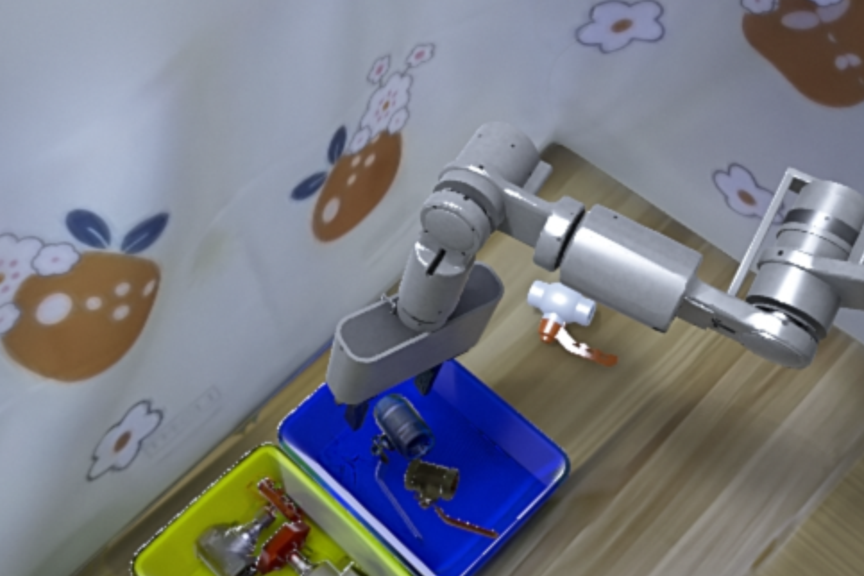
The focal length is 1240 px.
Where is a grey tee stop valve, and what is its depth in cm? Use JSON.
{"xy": [210, 544], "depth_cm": 122.0}
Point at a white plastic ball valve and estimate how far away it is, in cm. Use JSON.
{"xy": [569, 306], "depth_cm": 134.8}
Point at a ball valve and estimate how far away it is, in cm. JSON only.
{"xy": [442, 480], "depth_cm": 125.1}
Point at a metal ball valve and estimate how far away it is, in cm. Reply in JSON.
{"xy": [399, 437], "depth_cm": 127.3}
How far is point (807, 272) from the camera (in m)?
0.952
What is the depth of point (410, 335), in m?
1.075
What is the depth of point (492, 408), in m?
1.260
